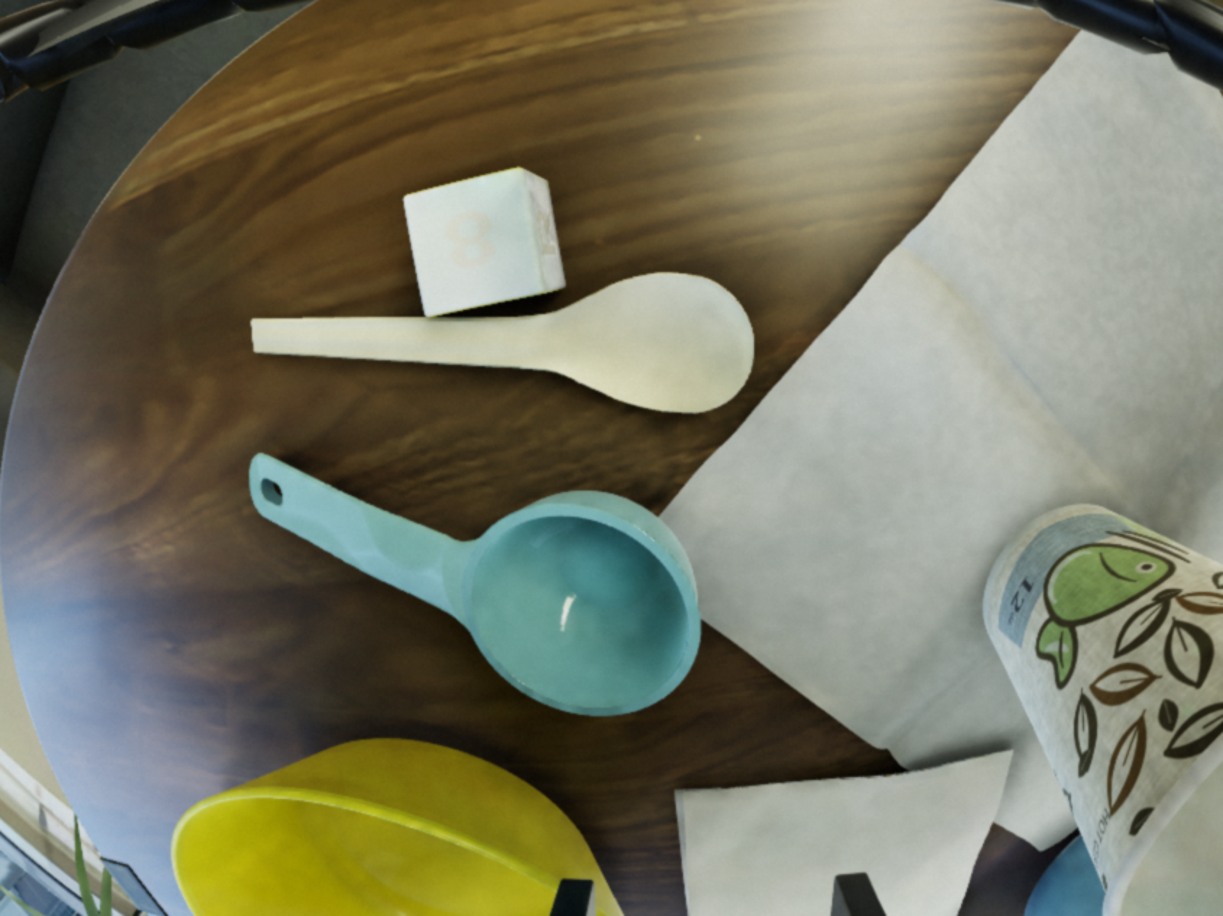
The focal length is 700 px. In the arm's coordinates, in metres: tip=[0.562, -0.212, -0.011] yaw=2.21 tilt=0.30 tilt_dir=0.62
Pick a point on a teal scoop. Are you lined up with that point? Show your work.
Teal scoop: pixel (543, 611)
Going straight down, the gripper lands at: (702, 685)
Offset right in the image ≈ -0.048 m
Offset up in the image ≈ 0.032 m
Image right, in the arm's axes = (cos(yaw), sin(yaw)) = (cos(2.21), sin(2.21)) = (-0.597, 0.803)
Image up, in the arm's axes = (-sin(yaw), cos(yaw)) = (-0.803, -0.597)
Move = offset right × image right + offset up × image up = -0.048 × (-0.597, 0.803) + 0.032 × (-0.803, -0.597) = (0.003, -0.058) m
Target = tip + move = (0.562, -0.212) + (0.003, -0.058) = (0.565, -0.270) m
Length of the move = √(0.003² + (-0.058)²) = 0.058 m
Lined up (within 0.02 m)? 0.058 ≥ 0.02, so no
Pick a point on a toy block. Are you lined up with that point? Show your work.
Toy block: pixel (465, 223)
Going straight down, the gripper lands at: (702, 685)
Offset right in the image ≈ -0.056 m
Offset up in the image ≈ 0.141 m
Image right, in the arm's axes = (cos(yaw), sin(yaw)) = (cos(2.21), sin(2.21)) = (-0.597, 0.803)
Image up, in the arm's axes = (-sin(yaw), cos(yaw)) = (-0.803, -0.597)
Move = offset right × image right + offset up × image up = -0.056 × (-0.597, 0.803) + 0.141 × (-0.803, -0.597) = (-0.080, -0.129) m
Target = tip + move = (0.562, -0.212) + (-0.080, -0.129) = (0.482, -0.341) m
Length of the move = √((-0.080)² + (-0.129)²) = 0.152 m
Lined up (within 0.02 m)? 0.152 ≥ 0.02, so no
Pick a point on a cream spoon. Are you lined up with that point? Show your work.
Cream spoon: pixel (646, 332)
Going straight down, the gripper lands at: (702, 685)
Offset right in the image ≈ -0.016 m
Offset up in the image ≈ 0.112 m
Image right, in the arm's axes = (cos(yaw), sin(yaw)) = (cos(2.21), sin(2.21)) = (-0.597, 0.803)
Image up, in the arm's axes = (-sin(yaw), cos(yaw)) = (-0.803, -0.597)
Move = offset right × image right + offset up × image up = -0.016 × (-0.597, 0.803) + 0.112 × (-0.803, -0.597) = (-0.080, -0.080) m
Target = tip + move = (0.562, -0.212) + (-0.080, -0.080) = (0.482, -0.292) m
Length of the move = √((-0.080)² + (-0.080)²) = 0.113 m
Lined up (within 0.02 m)? 0.113 ≥ 0.02, so no
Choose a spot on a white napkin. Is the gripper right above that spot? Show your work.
White napkin: pixel (887, 827)
Going straight down, the gripper lands at: (702, 685)
Offset right in the image ≈ 0.071 m
Offset up in the image ≈ -0.069 m
Image right, in the arm's axes = (cos(yaw), sin(yaw)) = (cos(2.21), sin(2.21)) = (-0.597, 0.803)
Image up, in the arm's axes = (-sin(yaw), cos(yaw)) = (-0.803, -0.597)
Move = offset right × image right + offset up × image up = 0.071 × (-0.597, 0.803) + (-0.069) × (-0.803, -0.597) = (0.013, 0.098) m
Target = tip + move = (0.562, -0.212) + (0.013, 0.098) = (0.575, -0.114) m
Length of the move = √(0.013² + 0.098²) = 0.099 m
Lined up (within 0.02 m)? 0.099 ≥ 0.02, so no
